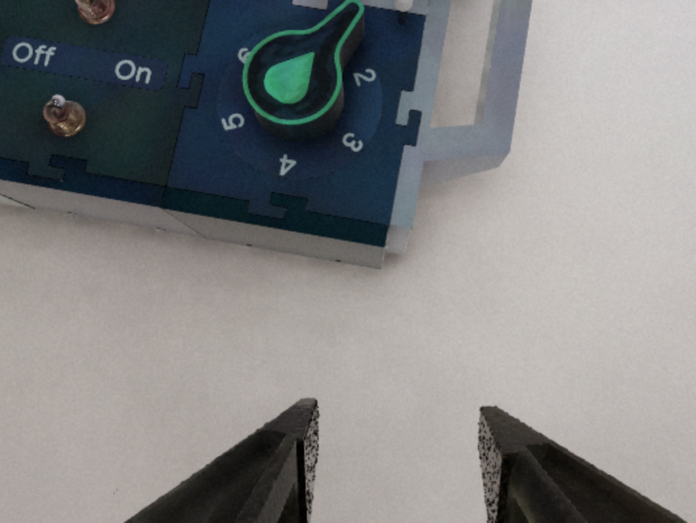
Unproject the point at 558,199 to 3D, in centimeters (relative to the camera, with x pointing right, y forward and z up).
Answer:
(12.2, 33.7, 3.6)

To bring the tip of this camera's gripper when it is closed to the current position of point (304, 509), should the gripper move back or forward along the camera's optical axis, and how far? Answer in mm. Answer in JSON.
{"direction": "back", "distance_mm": 19}

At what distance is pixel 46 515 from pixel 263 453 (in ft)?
0.92

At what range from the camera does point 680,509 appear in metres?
0.31

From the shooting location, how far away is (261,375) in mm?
329

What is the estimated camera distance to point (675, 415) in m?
0.32

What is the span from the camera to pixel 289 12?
0.27 m

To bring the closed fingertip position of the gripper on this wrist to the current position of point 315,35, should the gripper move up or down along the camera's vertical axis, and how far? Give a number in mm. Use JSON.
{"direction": "up", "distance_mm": 130}

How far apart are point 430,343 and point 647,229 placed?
141mm

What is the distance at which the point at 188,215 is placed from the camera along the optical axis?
0.874 feet

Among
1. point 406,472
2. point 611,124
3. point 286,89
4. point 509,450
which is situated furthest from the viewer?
point 611,124

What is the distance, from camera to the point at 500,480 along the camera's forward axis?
4.04 inches

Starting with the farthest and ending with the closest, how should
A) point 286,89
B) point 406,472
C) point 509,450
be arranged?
point 406,472, point 286,89, point 509,450

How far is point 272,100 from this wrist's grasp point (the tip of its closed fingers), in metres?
0.16

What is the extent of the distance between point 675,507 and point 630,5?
0.29 metres

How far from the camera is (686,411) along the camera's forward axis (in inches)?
12.47

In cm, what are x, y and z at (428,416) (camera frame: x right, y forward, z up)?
(4.5, 32.2, -8.5)

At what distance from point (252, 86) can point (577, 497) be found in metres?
0.20

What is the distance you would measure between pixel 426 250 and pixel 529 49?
5.44 inches

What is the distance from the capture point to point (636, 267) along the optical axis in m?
0.33

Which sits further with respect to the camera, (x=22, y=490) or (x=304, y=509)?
(x=22, y=490)

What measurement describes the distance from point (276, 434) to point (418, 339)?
0.746 feet

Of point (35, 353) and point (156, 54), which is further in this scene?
point (35, 353)

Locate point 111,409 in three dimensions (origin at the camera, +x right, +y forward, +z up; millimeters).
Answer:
(-130, 330, -81)

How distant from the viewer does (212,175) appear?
26.3 centimetres

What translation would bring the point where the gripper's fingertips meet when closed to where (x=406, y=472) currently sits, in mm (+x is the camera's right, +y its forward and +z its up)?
(21, 190, -79)

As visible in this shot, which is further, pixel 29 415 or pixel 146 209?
pixel 29 415
